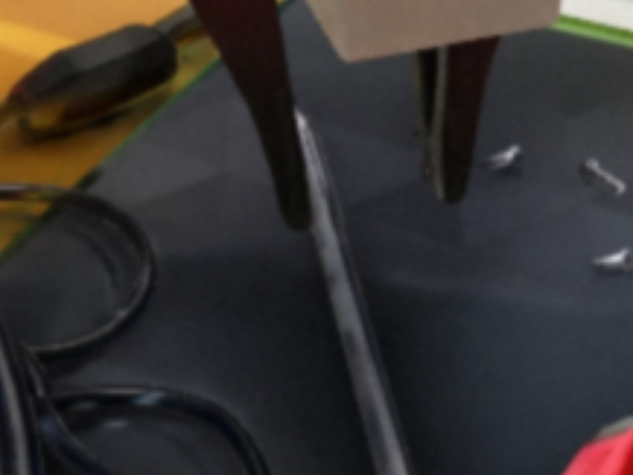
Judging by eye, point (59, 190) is 30 cm from the camera.
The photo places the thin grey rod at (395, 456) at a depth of 23 cm.
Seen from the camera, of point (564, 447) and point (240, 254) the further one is point (240, 254).
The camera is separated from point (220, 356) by 26 cm.
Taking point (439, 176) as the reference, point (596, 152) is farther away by 5 cm.
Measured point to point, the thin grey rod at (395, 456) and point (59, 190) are 12 cm apart.
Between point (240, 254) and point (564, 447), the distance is 9 cm.
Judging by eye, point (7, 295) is 28 cm from the camera.
